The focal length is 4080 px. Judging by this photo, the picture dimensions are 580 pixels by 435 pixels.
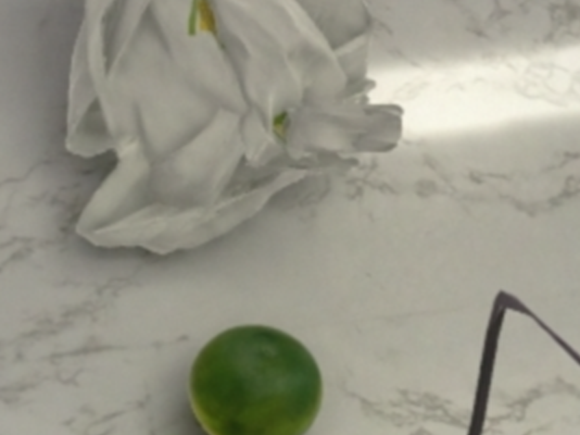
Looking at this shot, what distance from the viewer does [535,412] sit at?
2.313 metres

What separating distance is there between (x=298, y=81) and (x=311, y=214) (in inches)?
4.12

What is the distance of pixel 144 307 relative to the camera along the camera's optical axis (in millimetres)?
2336

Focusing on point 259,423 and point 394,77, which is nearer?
point 259,423

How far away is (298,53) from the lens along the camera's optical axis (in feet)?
7.518

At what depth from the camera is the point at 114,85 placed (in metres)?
2.319

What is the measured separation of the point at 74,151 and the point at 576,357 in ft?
1.821

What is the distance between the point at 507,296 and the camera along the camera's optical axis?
1918 mm

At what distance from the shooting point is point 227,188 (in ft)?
7.653

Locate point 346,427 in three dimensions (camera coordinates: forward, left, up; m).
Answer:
(2.304, -0.032, -0.118)

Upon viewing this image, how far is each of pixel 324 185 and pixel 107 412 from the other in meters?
0.194

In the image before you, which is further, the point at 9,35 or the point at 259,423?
the point at 9,35

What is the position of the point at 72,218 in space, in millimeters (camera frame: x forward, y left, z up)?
(2363, 126, -1)

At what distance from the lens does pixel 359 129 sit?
2.251m

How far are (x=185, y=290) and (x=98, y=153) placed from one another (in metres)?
0.094

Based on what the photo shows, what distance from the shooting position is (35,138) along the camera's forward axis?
2389 mm
